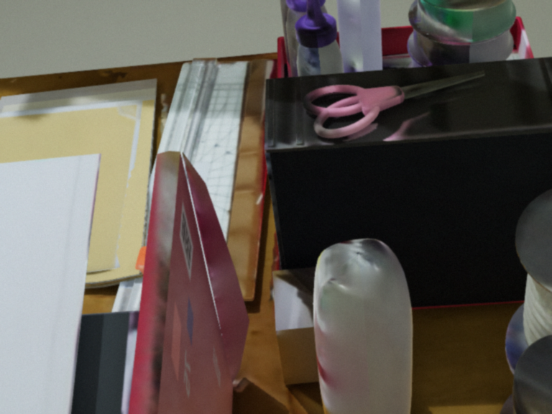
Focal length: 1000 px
Q: What's the camera depth reading for the yellow card at (139, 177), in centimetres? Just the number.
A: 84.7
Q: Need depth of the pink scissors at (381, 100) from the camera. Use centimetres. Just the number.
A: 63.5
Q: Under 120 centimetres from the camera, pixel (312, 62)? Write 1 for yes and 0 for no.
A: 1
Q: Say the depth of pixel (93, 344). Use centimetres. Just the number.
A: 54.1
Q: Tell me how far into the scene the red paper pack at (205, 366) sits, measured from the camera. Use centimetres. Just the number.
A: 57.9
Q: Need depth of pixel (309, 314) from the camera. Use centimetres. Just the number.
A: 65.9
Q: Tell me the distance from the viewpoint to pixel (336, 171). Use centimetres. Just the number.
A: 63.5
